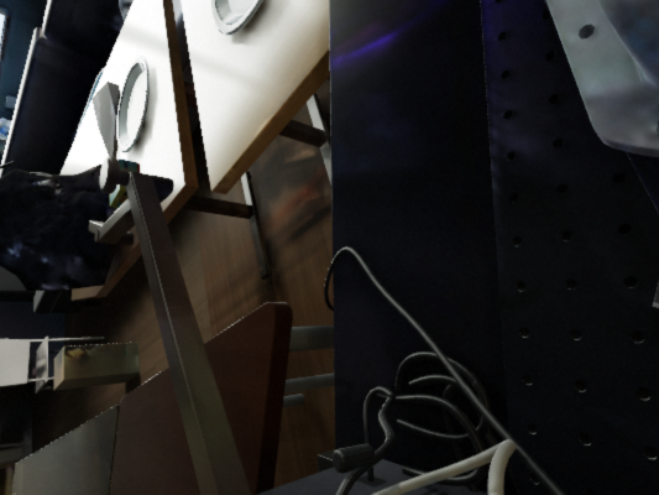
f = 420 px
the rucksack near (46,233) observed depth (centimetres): 104.9
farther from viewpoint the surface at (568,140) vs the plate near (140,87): plate near (140,87)
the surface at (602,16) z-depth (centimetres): 17.8
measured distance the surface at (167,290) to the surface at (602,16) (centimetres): 31.9
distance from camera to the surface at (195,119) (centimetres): 232.1
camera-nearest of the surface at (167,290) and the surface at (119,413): surface at (167,290)
